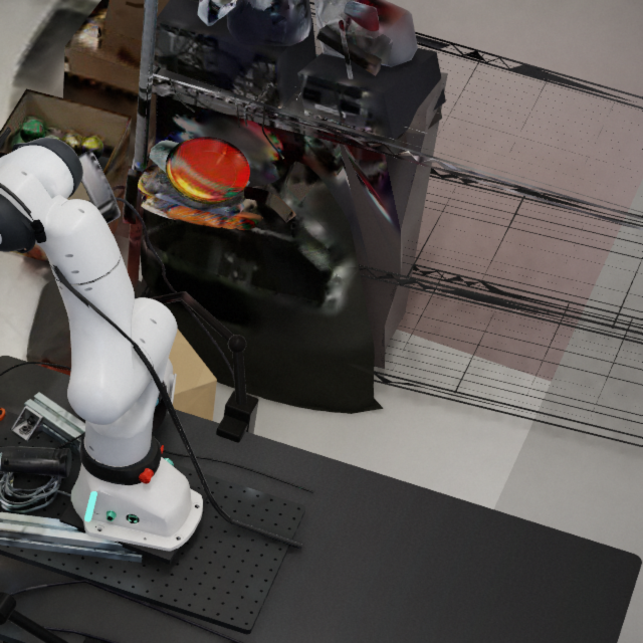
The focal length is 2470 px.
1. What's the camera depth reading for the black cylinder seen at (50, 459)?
Around 4.26 meters
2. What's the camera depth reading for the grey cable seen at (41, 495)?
Around 4.23 meters
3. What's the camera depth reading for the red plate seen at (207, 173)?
Around 5.08 meters
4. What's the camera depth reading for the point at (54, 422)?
Around 4.34 meters
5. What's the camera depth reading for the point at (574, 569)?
Around 4.30 meters
